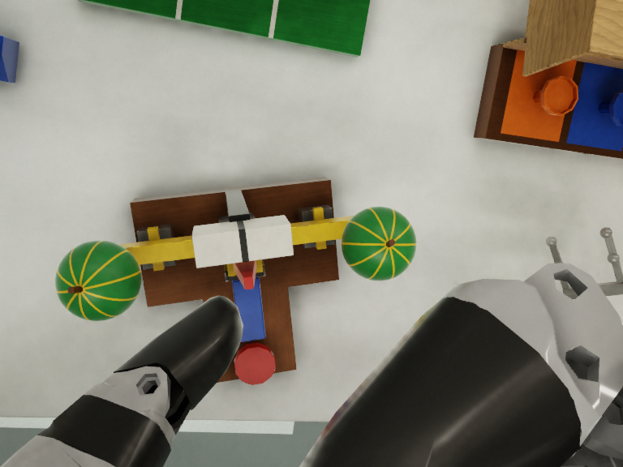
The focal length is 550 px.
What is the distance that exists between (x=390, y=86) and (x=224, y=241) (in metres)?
0.185

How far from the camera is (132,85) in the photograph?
339 mm

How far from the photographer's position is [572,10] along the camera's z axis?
289 millimetres

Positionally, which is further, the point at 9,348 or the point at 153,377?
the point at 9,348

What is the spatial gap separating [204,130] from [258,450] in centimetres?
98.4

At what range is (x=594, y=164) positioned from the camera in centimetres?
40.5

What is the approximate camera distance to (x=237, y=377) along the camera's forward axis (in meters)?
0.370

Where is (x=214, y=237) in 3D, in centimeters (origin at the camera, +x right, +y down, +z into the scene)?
(-4.3, 0.2, 24.2)

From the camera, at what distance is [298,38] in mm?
340

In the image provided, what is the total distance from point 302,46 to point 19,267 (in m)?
0.229

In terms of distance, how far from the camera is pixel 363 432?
0.111 feet

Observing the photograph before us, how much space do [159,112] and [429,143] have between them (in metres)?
0.182

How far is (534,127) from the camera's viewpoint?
0.370 meters

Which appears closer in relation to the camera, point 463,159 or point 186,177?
point 186,177

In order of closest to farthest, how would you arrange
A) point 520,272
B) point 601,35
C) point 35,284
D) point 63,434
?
1. point 63,434
2. point 601,35
3. point 35,284
4. point 520,272

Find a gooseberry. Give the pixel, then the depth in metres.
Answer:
(383, 250), 0.273 metres

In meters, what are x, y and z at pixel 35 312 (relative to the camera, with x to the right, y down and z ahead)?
(-0.180, 0.052, 0.358)

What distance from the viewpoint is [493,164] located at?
39.1cm
